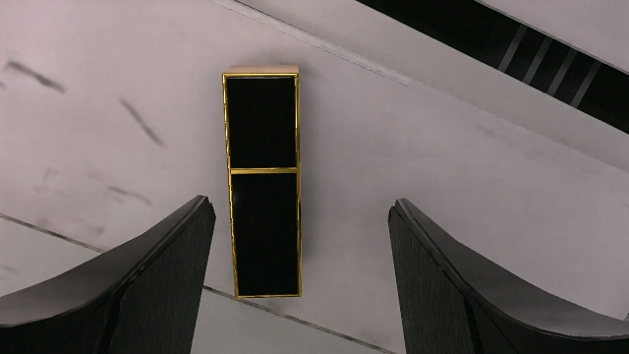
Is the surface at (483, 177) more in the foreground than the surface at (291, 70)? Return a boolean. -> False
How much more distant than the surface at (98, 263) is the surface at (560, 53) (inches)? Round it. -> 4 inches
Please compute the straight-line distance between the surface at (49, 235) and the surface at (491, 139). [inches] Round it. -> 6 inches
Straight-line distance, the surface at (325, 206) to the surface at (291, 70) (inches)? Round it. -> 2 inches
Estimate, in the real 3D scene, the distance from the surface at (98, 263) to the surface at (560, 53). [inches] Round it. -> 7 inches
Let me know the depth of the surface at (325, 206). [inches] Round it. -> 7 inches
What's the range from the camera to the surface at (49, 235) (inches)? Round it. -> 7 inches
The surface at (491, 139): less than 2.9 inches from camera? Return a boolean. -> False
